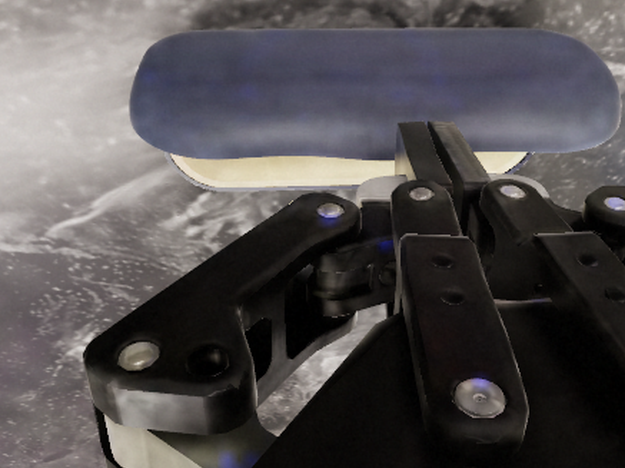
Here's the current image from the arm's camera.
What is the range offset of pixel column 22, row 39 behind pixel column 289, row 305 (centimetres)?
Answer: 12.0 cm.
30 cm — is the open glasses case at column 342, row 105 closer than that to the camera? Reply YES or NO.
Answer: YES.
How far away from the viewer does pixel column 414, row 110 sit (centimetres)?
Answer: 19.2 cm.
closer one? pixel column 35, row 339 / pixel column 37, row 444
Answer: Pixel column 35, row 339.
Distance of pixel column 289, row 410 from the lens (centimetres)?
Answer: 45.0 cm.
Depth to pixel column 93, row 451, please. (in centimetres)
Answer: 47.4 cm.
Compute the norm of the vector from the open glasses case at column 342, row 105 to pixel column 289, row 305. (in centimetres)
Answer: 8.3 cm.
